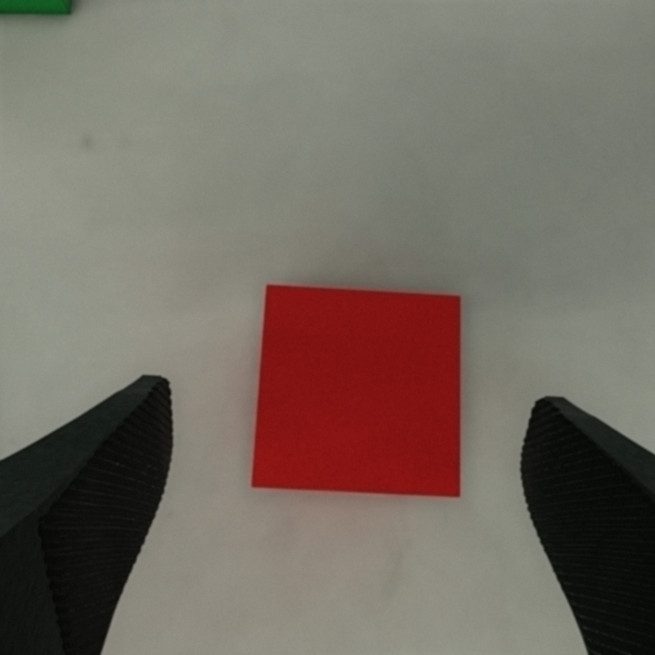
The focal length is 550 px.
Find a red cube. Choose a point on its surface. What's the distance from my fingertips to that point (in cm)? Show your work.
Where the fingertips would meet: pixel (350, 433), depth ≈ 11.5 cm
Red cube: pixel (383, 394), depth ≈ 13.2 cm
Ahead = object depth − fingertip depth = 13.2 − 11.5 = 1.7 cm
Right of the fingertips ≈ 0.9 cm
Down from the fingertips ≈ -0.6 cm
Straight-line distance = √(ahead² + right² + down²) = √(1.7² + 0.9² + (-0.6)²) = 2.0 cm
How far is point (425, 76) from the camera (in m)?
0.205
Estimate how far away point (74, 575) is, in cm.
7.4
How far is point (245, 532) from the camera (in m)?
0.171
